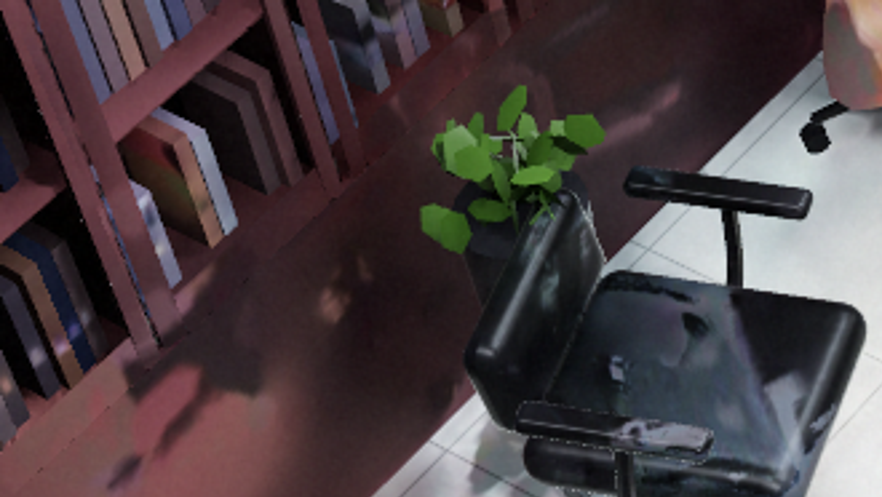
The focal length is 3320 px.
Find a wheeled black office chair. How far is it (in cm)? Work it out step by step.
Position in the image: (730, 399)
Opposite edges: (521, 456), (865, 336)
Apparent span = sqrt((865 - 521)^2 + (456 - 336)^2) = 364 px
Physical span: about 61.0 cm
Distance = focal length * physical span / apparent span = 3320 * 61.0 / 364 = 556.4 cm
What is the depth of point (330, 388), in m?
5.869
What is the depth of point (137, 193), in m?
5.413
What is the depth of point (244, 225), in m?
5.642
